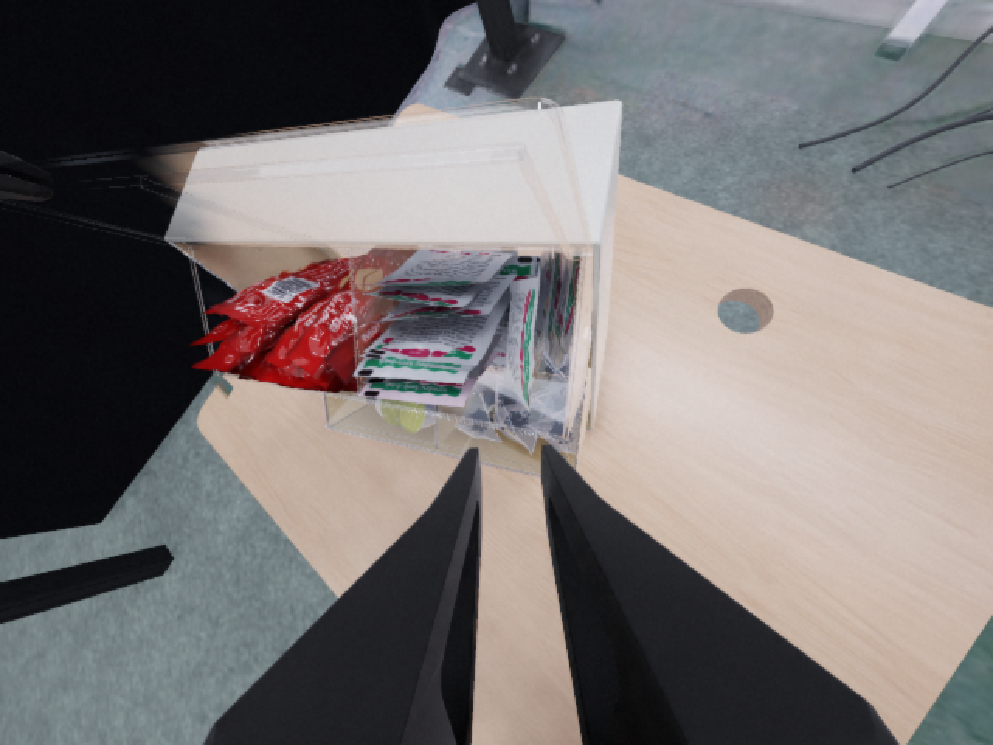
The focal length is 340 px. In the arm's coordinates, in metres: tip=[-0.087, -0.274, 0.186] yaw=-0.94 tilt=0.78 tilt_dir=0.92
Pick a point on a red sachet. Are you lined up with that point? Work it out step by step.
Red sachet: pixel (292, 294)
Going straight down, the gripper lands at: (564, 450)
Gap right in the picture: about -0.164 m
Gap up in the picture: about 0.111 m
Picture right, in the arm's axes = (cos(yaw), sin(yaw)) = (cos(-0.94), sin(-0.94)) = (0.590, -0.808)
Picture up, in the arm's axes = (-sin(yaw), cos(yaw)) = (0.808, 0.590)
Move = gap right * picture right + gap up * picture up = -0.164 * (0.590, -0.808) + 0.111 * (0.808, 0.590) = (-0.007, 0.198) m
Goal = tip + move = (-0.087, -0.274) + (-0.007, 0.198) = (-0.094, -0.076) m
Distance to move = sqrt((-0.007)^2 + 0.198^2) = 0.198 m
Lined up (within 0.02 m)? 0.198 >= 0.02, so no
